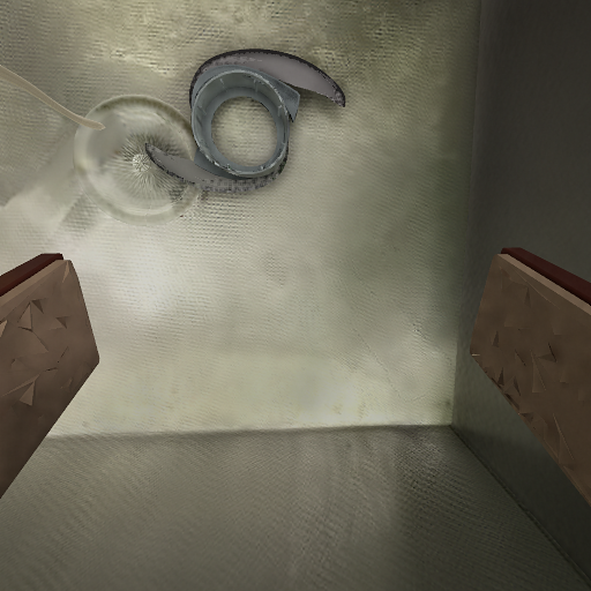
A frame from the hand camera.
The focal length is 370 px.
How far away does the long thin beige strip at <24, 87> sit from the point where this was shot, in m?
The camera is 0.174 m from the long thin beige strip at <24, 87>.
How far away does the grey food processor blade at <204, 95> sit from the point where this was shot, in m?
The camera is 0.235 m from the grey food processor blade at <204, 95>.
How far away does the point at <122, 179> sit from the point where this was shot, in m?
The camera is 0.276 m from the point at <122, 179>.
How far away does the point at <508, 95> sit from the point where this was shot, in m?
The camera is 0.229 m from the point at <508, 95>.
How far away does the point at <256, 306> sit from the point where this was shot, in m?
The camera is 0.282 m from the point at <256, 306>.
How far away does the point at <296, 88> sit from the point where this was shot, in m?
The camera is 0.257 m from the point at <296, 88>.
